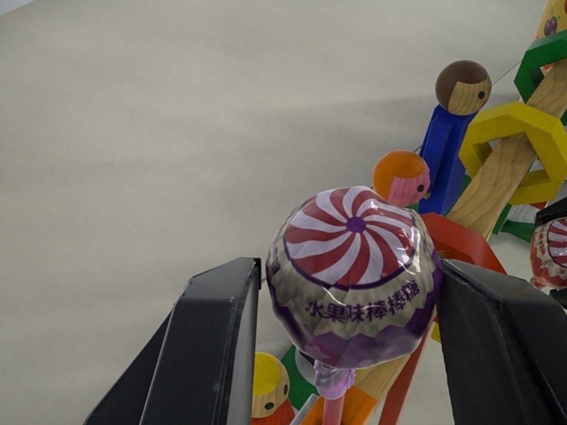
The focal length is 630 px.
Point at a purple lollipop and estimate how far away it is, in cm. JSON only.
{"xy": [344, 268], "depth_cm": 8.4}
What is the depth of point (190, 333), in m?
0.07
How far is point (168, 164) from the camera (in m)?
0.51
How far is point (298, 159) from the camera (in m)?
0.51
